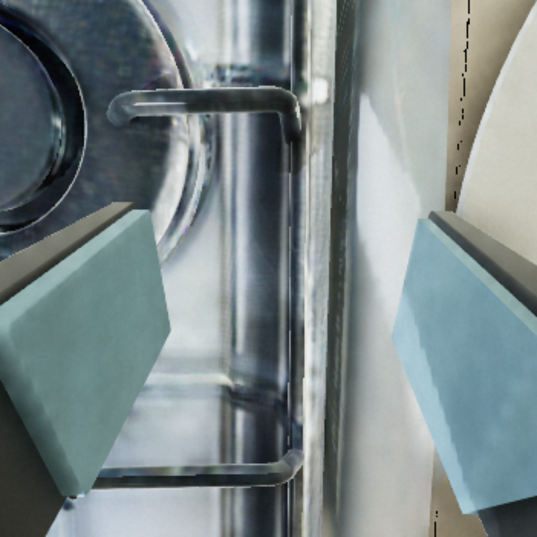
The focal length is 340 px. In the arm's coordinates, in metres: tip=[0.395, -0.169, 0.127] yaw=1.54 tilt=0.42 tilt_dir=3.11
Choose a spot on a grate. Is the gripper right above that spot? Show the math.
Grate: pixel (124, 103)
Spot straight below the gripper: (283, 267)
Offset right in the picture ≈ -0.051 m
Offset up in the picture ≈ 0.050 m
Picture right, in the arm's axes = (cos(yaw), sin(yaw)) = (cos(1.54), sin(1.54)) = (0.031, 1.000)
Picture up, in the arm's axes = (-sin(yaw), cos(yaw)) = (-1.000, 0.031)
Move = offset right × picture right + offset up × picture up = -0.051 × (0.031, 1.000) + 0.050 × (-1.000, 0.031) = (-0.052, -0.049) m
New position = tip + move = (0.395, -0.169) + (-0.052, -0.049) = (0.343, -0.218) m
Length of the move = √((-0.052)² + (-0.049)²) = 0.071 m
Lined up (within 0.02 m)? 0.071 ≥ 0.02, so no
